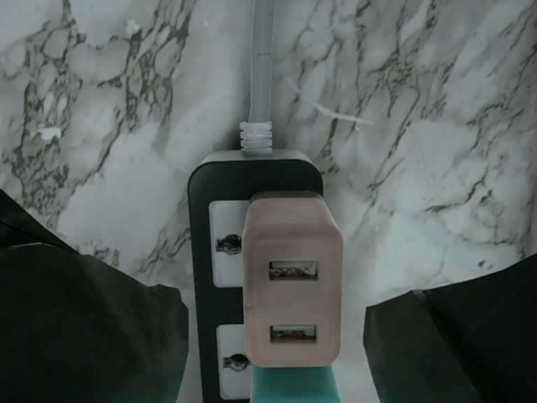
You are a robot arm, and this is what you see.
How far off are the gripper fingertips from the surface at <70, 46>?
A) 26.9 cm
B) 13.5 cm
B)
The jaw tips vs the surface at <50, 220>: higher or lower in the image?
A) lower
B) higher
A)
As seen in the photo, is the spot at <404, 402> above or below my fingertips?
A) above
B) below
B)
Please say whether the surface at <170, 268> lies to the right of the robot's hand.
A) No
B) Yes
A)
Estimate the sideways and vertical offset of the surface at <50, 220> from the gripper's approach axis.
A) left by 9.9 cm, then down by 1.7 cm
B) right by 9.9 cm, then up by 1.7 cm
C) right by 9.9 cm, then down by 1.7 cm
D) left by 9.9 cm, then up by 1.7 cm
A)
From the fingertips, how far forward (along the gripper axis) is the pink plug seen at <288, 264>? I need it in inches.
0.3 in
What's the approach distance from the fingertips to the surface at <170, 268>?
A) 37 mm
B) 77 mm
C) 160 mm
B)
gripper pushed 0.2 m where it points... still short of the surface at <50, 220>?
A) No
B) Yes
A)
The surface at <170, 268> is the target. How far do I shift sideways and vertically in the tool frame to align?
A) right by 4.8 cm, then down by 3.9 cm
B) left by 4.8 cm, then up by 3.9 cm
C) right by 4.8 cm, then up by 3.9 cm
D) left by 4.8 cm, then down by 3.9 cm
D)
